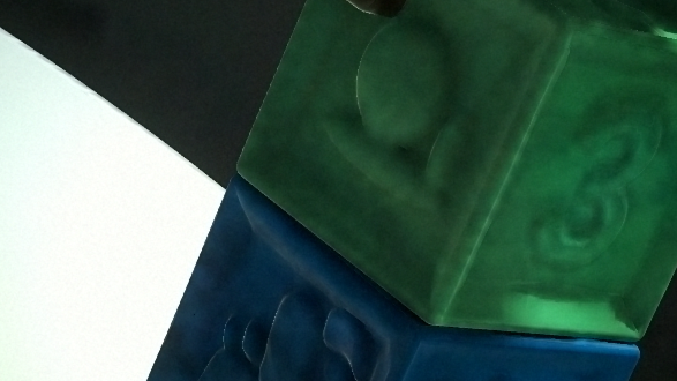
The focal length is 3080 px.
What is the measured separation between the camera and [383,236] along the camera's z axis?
49.7 cm

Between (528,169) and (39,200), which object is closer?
(528,169)

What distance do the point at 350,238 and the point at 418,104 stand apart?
2.6cm

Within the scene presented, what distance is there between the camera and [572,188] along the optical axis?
0.49 meters

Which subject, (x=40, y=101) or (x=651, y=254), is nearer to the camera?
(x=651, y=254)

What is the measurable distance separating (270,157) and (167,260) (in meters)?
0.29

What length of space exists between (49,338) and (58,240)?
0.07 meters

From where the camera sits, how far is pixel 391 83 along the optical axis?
494mm

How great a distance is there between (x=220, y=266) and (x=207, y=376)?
1.9cm

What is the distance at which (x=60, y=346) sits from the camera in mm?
715

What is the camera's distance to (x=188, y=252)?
816mm

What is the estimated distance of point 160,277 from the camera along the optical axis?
78.8 centimetres

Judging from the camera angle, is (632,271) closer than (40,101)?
Yes

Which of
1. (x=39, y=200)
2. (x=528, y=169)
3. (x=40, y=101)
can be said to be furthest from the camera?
(x=40, y=101)

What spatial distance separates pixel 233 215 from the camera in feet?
1.71

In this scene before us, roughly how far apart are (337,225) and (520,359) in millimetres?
37

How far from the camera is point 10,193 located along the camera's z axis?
799 mm

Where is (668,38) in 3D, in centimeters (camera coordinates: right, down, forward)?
(5.2, -2.4, 48.8)

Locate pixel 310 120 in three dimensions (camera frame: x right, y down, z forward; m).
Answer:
(-0.005, -0.012, 0.511)

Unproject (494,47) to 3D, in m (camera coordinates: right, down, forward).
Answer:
(0.024, -0.022, 0.484)

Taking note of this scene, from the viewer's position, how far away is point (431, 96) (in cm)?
48.9

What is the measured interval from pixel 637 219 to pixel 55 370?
0.743 ft

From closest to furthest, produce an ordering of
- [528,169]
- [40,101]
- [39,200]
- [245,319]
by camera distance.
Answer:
[528,169]
[245,319]
[39,200]
[40,101]
